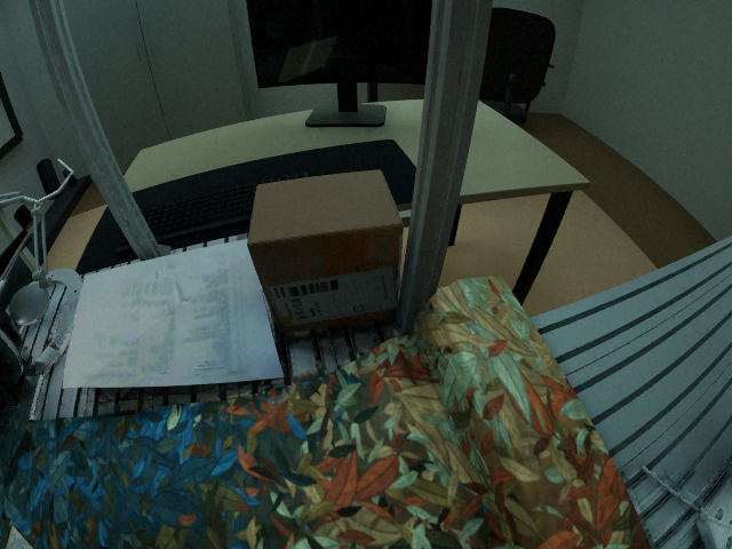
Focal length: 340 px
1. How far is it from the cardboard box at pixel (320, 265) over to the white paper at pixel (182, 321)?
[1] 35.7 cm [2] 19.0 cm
2
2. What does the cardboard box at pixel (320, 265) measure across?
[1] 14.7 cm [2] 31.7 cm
1
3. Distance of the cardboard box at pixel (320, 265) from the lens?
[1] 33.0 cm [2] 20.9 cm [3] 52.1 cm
1
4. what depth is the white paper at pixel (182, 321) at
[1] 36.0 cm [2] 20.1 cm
1
